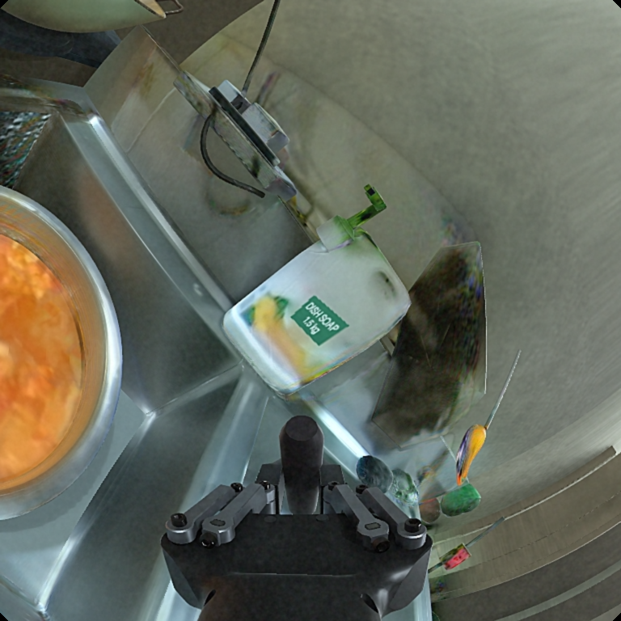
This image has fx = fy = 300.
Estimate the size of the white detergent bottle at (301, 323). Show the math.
Physical span ≈ 22.7 cm
Edges: (249, 363), (387, 260)
Span in the image = √((387 − 249)² + (363 − 260)²) = 172 px
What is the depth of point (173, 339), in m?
0.388
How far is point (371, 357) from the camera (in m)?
0.473
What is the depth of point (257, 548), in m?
0.075
